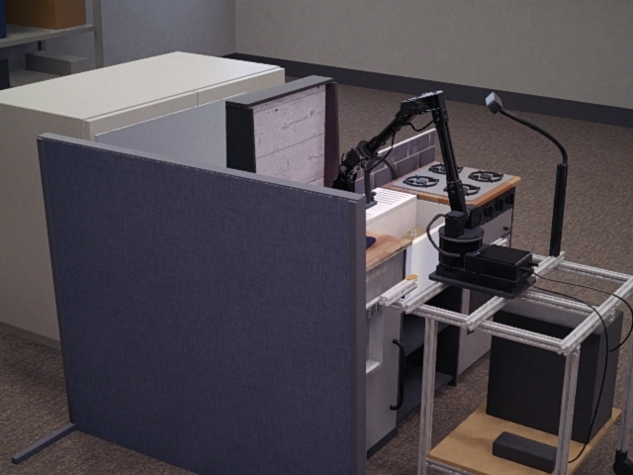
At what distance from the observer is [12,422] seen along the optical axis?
9.493ft

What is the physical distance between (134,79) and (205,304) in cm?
119.0

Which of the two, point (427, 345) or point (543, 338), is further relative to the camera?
point (427, 345)

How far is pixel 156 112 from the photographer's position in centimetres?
316.5

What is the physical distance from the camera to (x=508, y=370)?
2541 mm

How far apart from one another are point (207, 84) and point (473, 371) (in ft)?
3.788

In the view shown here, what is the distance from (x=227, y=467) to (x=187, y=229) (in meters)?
0.585

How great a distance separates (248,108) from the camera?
2403 mm

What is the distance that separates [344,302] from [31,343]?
1416mm

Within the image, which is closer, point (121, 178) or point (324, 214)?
point (324, 214)

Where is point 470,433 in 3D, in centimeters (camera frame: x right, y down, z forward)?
(34.5, 44.0, 252.7)

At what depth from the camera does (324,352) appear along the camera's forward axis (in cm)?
233.1

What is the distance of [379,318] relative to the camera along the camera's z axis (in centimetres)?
263.0

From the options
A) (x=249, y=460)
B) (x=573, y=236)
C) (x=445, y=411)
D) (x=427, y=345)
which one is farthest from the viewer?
(x=573, y=236)

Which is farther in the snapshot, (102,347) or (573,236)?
(573,236)

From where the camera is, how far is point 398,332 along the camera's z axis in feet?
8.997

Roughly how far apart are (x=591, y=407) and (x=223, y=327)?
32.39 inches

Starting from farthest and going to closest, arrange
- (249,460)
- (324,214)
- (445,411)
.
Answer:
(445,411) > (249,460) > (324,214)

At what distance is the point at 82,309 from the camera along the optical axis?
268.9 centimetres

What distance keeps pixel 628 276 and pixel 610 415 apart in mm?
326

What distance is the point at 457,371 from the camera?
310.6 centimetres

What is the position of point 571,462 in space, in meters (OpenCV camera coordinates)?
(0.535, 0.472, 2.364)

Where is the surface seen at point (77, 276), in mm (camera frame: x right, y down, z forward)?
(-563, 92, 2659)
